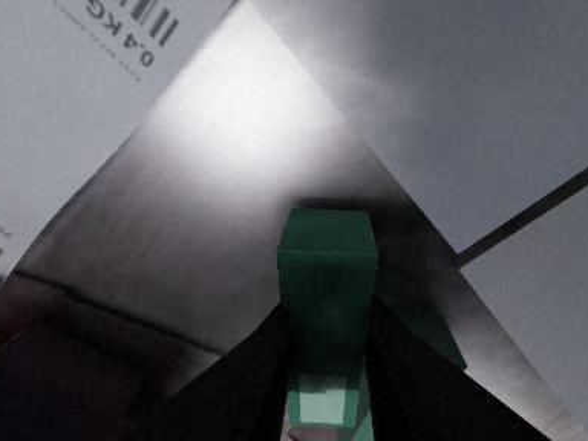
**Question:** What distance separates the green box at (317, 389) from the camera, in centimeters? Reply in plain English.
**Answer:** The estimated depth of the green box at (317, 389) from the camera is 11 cm.

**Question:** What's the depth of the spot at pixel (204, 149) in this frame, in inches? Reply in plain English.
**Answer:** The range from the camera to the spot at pixel (204, 149) is 4 in.

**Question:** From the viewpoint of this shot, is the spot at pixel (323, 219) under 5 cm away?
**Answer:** no

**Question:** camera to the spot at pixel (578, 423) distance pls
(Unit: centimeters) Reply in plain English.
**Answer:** The range from the camera to the spot at pixel (578, 423) is 17 cm.

